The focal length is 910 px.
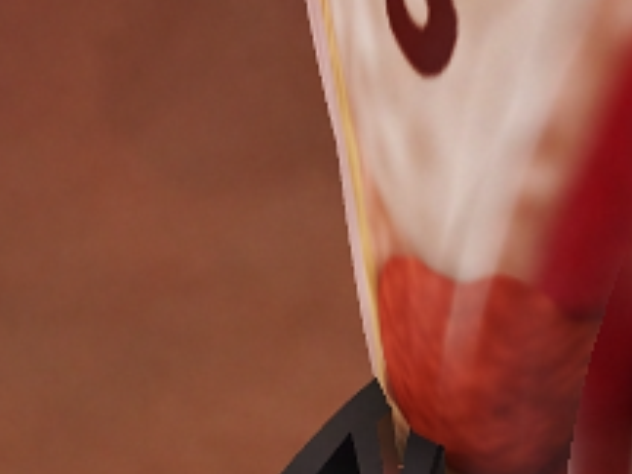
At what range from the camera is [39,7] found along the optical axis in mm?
336

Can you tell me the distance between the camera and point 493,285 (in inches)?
3.41

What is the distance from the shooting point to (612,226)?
8.1 cm

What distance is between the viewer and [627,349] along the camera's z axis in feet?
0.338

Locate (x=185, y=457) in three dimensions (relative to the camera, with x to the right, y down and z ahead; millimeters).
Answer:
(-43, 79, 374)

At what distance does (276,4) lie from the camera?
0.369m

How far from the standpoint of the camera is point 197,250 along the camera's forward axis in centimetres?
36.5

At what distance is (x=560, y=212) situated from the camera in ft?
0.258

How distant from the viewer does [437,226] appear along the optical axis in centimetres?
8.7

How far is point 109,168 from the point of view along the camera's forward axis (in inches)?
13.76
